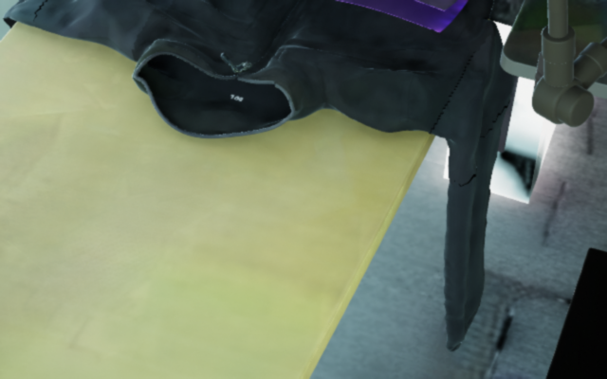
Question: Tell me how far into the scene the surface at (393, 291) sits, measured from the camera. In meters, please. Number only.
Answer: 2.7

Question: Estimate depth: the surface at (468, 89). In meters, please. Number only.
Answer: 1.9

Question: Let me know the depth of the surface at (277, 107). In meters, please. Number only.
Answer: 1.9

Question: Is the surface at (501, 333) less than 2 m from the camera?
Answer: no

